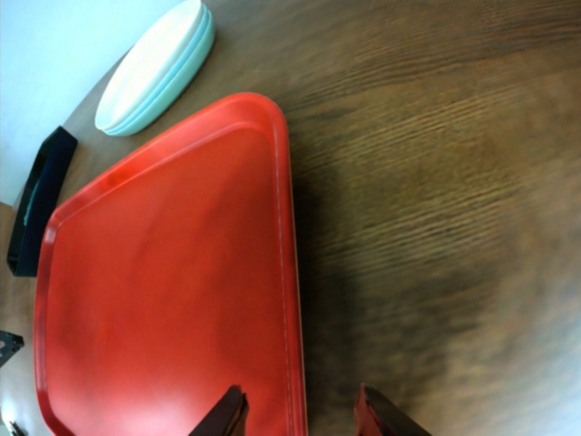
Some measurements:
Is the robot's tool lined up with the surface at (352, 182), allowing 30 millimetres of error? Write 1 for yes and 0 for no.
0
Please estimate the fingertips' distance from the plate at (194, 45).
Measured from the fingertips, the plate at (194, 45) is 27.4 centimetres away.
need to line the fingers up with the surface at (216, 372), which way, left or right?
For alignment with the surface at (216, 372), the direction of travel is left.
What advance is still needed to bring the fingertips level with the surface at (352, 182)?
The gripper's remaining advance to be level with the surface at (352, 182) is 7.9 centimetres.
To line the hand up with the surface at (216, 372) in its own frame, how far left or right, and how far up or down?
The alignment correction needed for the surface at (216, 372) in gripper coordinates is 4.3 centimetres left and 4.2 centimetres down.
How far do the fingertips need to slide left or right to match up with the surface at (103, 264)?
Relative to the jaws, the side-to-side position of the surface at (103, 264) is 17.6 centimetres left.
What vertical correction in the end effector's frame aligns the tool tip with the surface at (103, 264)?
The up/down move of the end effector in its own frame that lines it up with the surface at (103, 264) is 2.5 centimetres down.
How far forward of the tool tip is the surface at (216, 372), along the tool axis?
The forward distance from the fingertips along the gripper's axis to the surface at (216, 372) is 5.1 centimetres.
